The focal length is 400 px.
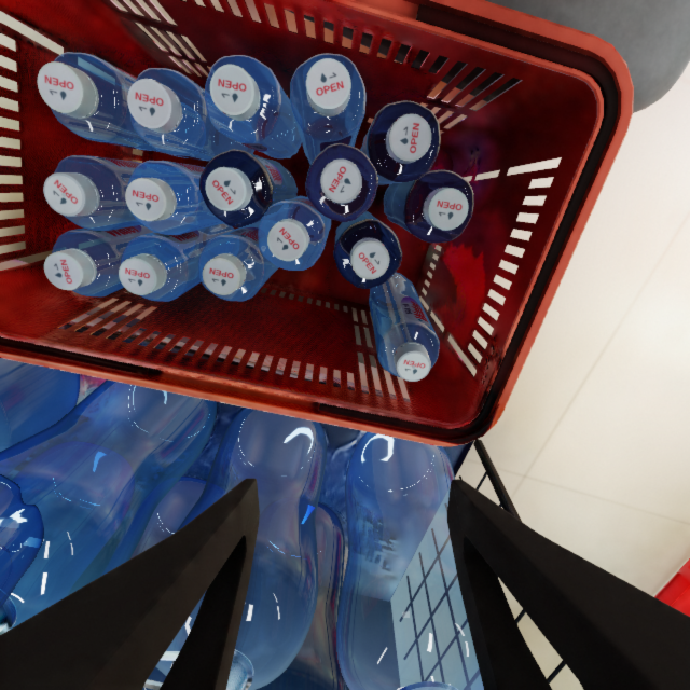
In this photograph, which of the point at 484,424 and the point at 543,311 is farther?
the point at 484,424

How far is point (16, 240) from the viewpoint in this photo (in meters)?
0.35

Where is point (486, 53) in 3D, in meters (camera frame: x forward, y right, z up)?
(0.263, 0.093, 0.192)

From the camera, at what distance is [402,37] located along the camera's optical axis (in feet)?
0.88

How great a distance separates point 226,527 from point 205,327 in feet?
1.17

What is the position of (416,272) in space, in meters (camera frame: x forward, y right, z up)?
(0.560, 0.101, 0.102)

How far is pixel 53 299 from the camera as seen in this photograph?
15.25 inches

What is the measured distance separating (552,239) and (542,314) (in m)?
0.06

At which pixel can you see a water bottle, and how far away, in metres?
(356, 253), 0.319 metres

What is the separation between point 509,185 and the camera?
373 mm

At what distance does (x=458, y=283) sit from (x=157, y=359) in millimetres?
314

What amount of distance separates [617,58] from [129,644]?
36.8 cm

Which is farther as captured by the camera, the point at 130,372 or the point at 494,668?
the point at 130,372

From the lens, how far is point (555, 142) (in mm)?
315

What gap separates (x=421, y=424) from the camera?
1.200ft

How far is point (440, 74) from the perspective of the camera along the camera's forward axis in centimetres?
31.0

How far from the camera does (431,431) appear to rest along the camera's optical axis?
1.207 ft
